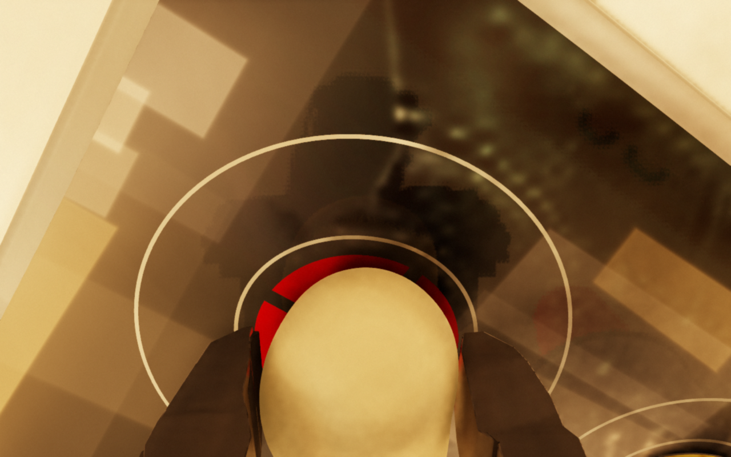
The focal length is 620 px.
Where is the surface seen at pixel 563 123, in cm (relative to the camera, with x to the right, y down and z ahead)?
(4.1, -2.2, 13.0)

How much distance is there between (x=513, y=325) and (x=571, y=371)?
2.2 centimetres

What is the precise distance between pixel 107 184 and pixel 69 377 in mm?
58

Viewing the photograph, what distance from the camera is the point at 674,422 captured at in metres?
0.168

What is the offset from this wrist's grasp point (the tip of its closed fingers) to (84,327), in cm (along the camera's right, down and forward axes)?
(-6.8, -0.9, 0.5)

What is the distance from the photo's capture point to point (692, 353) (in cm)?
15.8

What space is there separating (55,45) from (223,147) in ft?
0.127

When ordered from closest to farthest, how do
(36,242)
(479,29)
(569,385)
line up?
(479,29) < (36,242) < (569,385)

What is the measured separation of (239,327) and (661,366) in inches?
4.25

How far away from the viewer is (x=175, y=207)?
138 millimetres

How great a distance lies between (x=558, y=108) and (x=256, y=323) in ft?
0.282

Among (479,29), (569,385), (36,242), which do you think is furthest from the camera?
(569,385)

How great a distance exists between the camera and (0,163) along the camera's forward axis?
13.7cm

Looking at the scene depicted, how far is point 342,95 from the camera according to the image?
127 millimetres

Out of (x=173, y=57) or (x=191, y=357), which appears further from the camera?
(x=191, y=357)

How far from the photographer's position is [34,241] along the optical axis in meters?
0.141

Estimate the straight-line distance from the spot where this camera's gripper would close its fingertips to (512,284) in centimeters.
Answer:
4.2

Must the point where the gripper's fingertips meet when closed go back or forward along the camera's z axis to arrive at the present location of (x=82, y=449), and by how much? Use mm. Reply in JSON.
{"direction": "forward", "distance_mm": 24}

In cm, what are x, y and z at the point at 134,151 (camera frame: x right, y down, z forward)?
(-4.9, -1.6, 13.2)

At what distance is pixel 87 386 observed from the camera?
16.1 centimetres

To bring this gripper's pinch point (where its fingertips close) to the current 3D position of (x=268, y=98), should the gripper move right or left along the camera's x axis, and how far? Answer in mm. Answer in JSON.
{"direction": "left", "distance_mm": 18}

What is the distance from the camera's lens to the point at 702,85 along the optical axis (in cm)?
13.0

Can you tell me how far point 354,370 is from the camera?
0.116m

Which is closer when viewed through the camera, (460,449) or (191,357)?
(460,449)

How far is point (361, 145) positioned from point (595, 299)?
69 millimetres

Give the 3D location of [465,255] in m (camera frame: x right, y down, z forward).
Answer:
(0.023, 0.006, 0.144)
